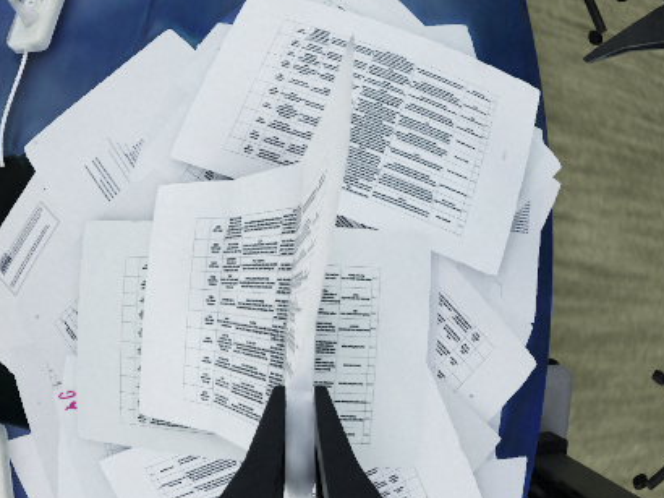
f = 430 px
**Left or right of the gripper: the white table sheet at (481, 364)?**
Right

**how far do I still have to push forward to be even with the white table sheet at (481, 364)**
163 mm

